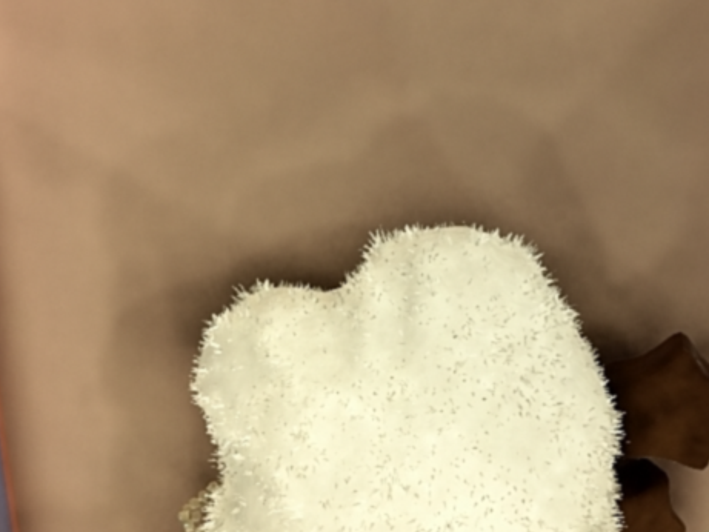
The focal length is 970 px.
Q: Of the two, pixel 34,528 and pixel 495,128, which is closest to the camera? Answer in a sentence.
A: Checking pixel 34,528 against pixel 495,128, the one with less depth is pixel 495,128.
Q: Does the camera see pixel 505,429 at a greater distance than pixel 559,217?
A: No
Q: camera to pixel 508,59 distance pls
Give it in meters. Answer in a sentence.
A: The distance from the camera to pixel 508,59 is 0.155 metres.
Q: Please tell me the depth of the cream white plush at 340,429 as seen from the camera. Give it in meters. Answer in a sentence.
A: The cream white plush at 340,429 has a depth from the camera of 0.144 metres.
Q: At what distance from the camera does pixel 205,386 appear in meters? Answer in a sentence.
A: From the viewpoint of this photo, pixel 205,386 is 0.156 metres away.
